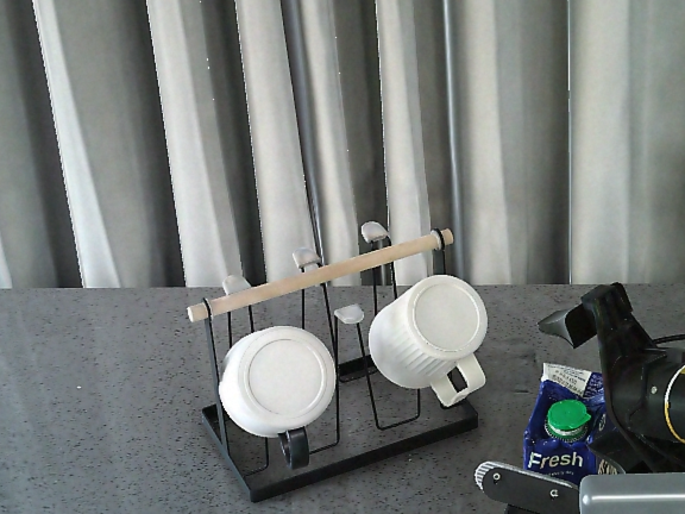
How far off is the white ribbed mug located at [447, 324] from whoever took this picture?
5.4 feet from the camera.
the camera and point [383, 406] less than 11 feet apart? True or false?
true
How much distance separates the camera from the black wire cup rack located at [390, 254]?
Looks like 5.6 feet.
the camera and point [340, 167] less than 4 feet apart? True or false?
false
